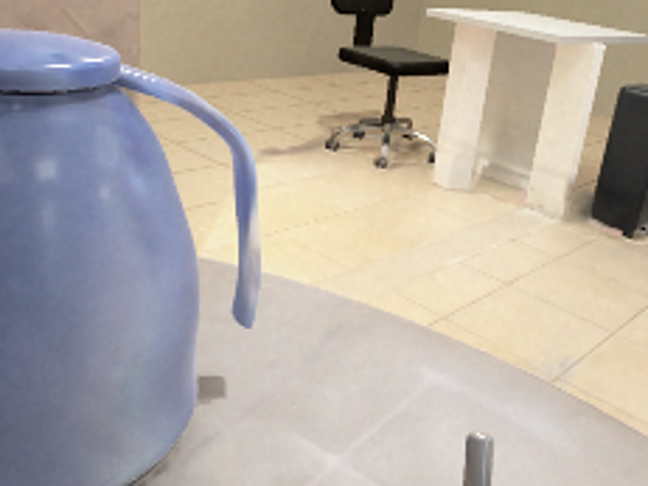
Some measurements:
- point-to-point distance the lavender blue thermos jug near (9, 310)–the spot at pixel (102, 237): 37 mm
- sensor-to-spot at pixel (40, 254) distance: 245 mm
- the lavender blue thermos jug near (9, 310) depth (from camera): 244 mm
- spatial distance the spot at pixel (91, 332) to the spot at pixel (40, 254): 33 mm
- straight-line distance the spot at pixel (77, 442) to the spot at pixel (161, 436): 41 mm
- depth to the spot at pixel (91, 332): 258 mm
- depth of the spot at pixel (161, 436): 304 mm
- the spot at pixel (54, 116) depth (from camera): 250 mm
